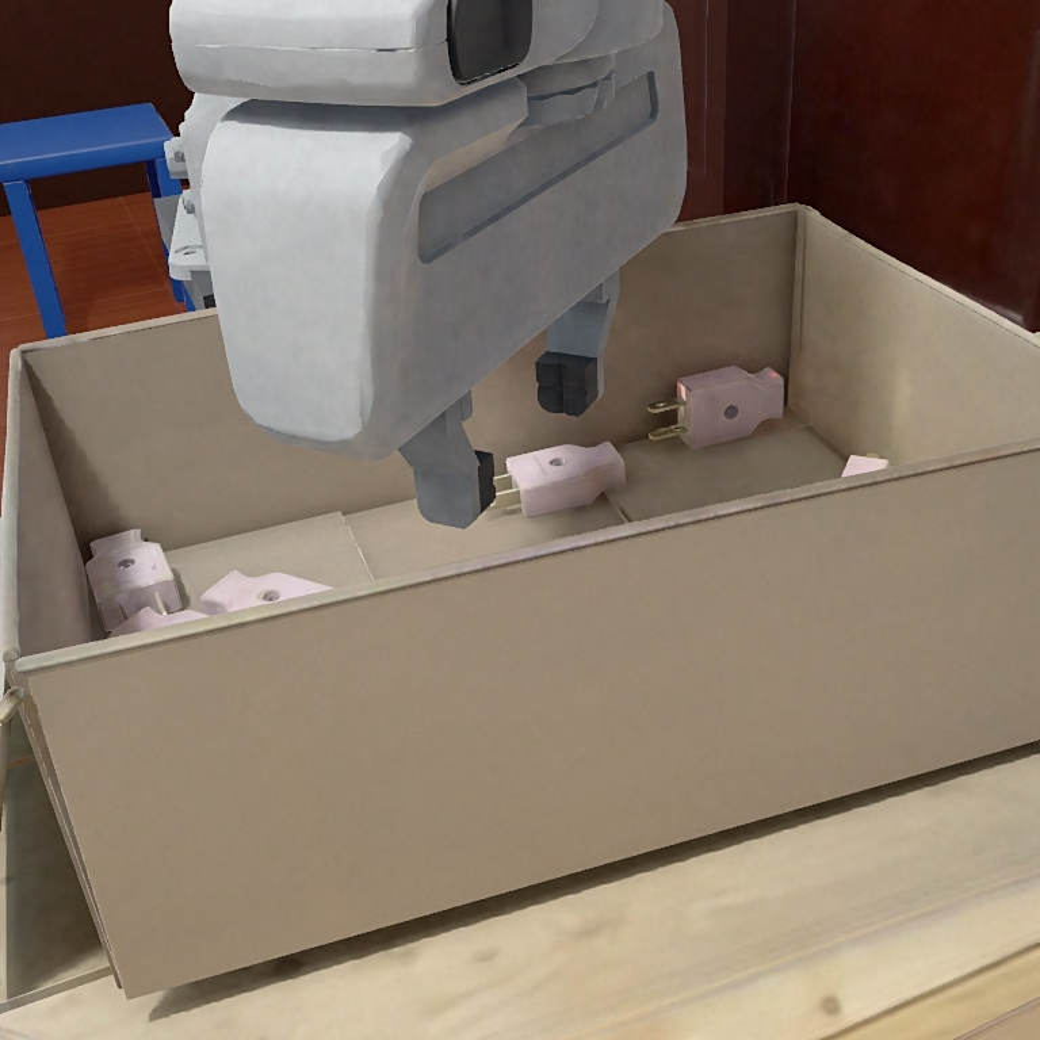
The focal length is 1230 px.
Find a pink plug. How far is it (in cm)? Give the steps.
Pixel: (730, 400)
Endpoints: (707, 372), (723, 441)
Span in the image = √((723 − 707)² + (441 − 372)²) = 71 px
Real span ≈ 2.9 cm
Depth = focal length × real span / span in the image = 1230 × 2.9 / 71 = 50.2 cm
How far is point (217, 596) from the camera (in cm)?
42.2
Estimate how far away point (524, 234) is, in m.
0.317
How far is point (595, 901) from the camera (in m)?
0.324
